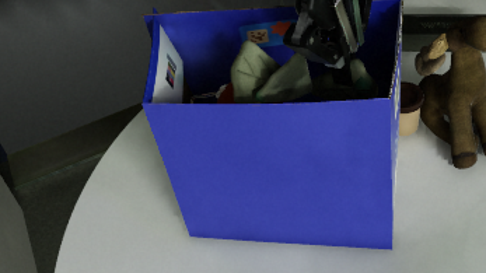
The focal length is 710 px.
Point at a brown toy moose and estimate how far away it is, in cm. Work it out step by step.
Pixel: (469, 34)
Opposite edges: (462, 19), (462, 169)
Apparent span = 169 − 19 = 150 px
Actual span ≈ 17.6 cm
Distance from the camera = focal length × actual span / apparent span = 710 × 17.6 / 150 = 83.3 cm
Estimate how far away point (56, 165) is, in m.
2.50
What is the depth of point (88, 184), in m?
0.94
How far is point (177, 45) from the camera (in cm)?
79.9
